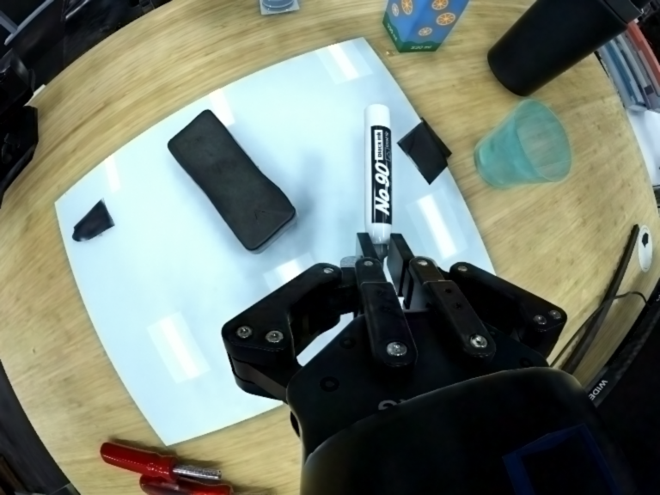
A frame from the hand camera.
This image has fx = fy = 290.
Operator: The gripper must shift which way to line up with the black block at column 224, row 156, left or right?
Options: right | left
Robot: left
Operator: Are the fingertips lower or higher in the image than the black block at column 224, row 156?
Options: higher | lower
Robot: lower
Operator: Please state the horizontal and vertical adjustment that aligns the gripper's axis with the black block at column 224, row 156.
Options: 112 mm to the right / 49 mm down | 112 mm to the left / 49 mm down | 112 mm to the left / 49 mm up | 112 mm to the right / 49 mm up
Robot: 112 mm to the left / 49 mm up
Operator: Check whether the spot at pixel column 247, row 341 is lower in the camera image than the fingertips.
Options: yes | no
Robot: yes
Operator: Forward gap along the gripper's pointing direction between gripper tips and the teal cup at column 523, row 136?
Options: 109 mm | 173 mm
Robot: 109 mm
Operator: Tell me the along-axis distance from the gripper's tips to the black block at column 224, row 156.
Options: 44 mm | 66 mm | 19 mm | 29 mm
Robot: 66 mm
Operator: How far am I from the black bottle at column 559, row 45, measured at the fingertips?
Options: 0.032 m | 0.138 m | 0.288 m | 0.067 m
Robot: 0.288 m
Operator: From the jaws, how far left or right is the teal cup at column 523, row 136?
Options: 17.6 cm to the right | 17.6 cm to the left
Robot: 17.6 cm to the right
